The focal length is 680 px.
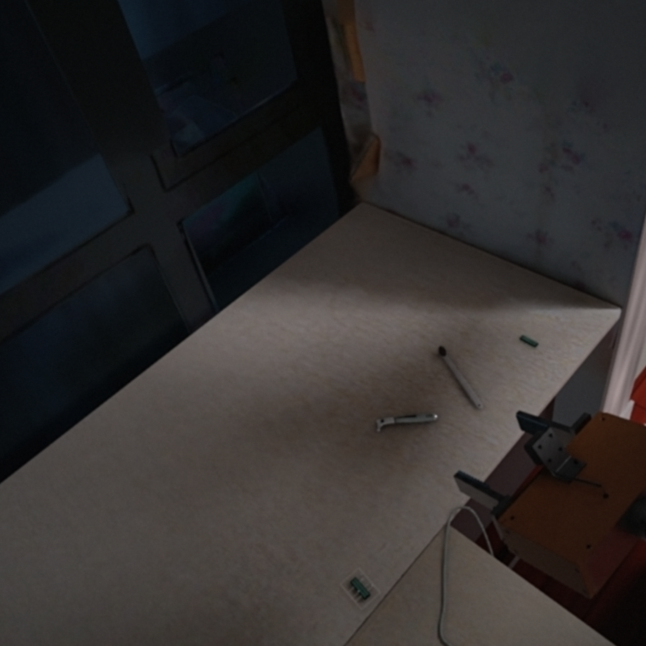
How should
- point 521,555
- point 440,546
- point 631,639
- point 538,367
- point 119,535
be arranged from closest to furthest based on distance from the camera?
point 521,555 → point 440,546 → point 119,535 → point 538,367 → point 631,639

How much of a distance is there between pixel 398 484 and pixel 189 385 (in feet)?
1.703

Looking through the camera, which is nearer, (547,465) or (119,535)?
(547,465)

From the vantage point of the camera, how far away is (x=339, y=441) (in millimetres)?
1305

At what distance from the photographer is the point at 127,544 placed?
4.067ft

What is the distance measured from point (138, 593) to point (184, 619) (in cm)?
10.2

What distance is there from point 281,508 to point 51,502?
0.459 meters

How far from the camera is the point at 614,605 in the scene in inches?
62.38

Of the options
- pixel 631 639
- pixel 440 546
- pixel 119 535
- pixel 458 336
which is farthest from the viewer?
pixel 631 639

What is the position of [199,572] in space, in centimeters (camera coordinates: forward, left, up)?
(117.6, 21.2, -43.2)

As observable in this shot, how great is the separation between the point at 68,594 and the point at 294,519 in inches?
16.08

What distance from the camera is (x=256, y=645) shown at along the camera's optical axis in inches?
42.21

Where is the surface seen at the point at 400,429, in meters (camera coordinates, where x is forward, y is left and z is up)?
(1.298, -0.150, -0.206)

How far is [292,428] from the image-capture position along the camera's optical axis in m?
1.346

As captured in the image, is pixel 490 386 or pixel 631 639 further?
pixel 631 639

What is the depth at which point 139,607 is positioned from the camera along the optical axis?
1154 millimetres

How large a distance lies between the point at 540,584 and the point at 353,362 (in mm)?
781

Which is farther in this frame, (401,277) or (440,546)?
(401,277)

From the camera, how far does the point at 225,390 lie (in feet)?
4.740

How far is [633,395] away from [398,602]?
4.037 feet

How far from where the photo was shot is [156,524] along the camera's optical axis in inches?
49.45

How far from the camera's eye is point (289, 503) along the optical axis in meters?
1.234

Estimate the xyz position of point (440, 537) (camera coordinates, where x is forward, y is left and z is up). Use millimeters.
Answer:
(1136, -201, -367)
